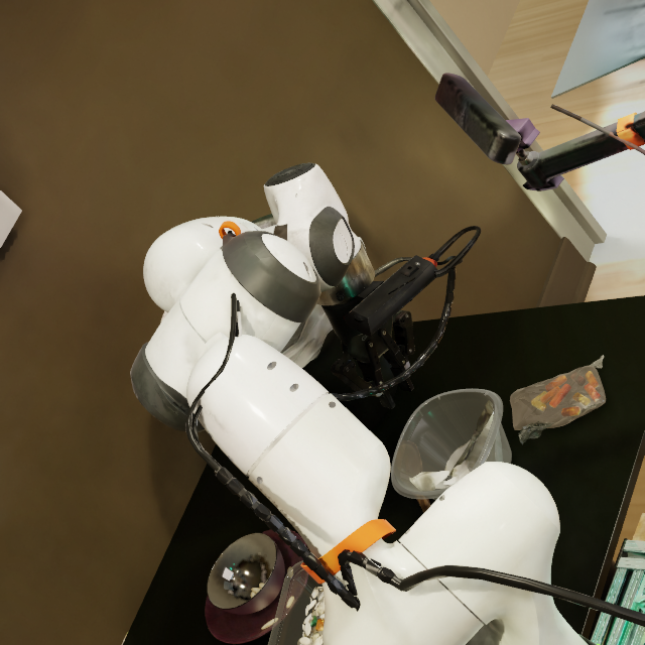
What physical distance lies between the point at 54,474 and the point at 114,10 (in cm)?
73.1

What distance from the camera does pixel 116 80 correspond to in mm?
2497

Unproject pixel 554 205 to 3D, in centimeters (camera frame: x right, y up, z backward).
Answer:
(48.6, 24.6, -334.9)

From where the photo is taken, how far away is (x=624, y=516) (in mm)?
1985

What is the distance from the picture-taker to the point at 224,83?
8.761 ft

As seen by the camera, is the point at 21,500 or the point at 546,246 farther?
the point at 546,246

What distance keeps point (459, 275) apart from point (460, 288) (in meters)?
0.03

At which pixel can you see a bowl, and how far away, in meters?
[228,595], 2.284 meters

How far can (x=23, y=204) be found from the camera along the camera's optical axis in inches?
92.37

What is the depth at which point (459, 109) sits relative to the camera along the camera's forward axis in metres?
1.77

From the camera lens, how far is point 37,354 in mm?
2342

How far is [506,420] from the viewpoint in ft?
7.24

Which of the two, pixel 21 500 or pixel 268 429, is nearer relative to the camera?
pixel 268 429

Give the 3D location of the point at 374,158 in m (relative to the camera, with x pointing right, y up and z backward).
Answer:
(0.095, 0.301, -2.938)

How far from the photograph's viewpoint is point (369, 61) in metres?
2.95

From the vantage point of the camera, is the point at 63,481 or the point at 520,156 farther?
the point at 63,481

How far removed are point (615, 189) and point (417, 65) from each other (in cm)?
68.9

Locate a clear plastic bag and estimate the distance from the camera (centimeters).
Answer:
(588,389), 210.8 centimeters

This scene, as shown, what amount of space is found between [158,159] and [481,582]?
1300mm
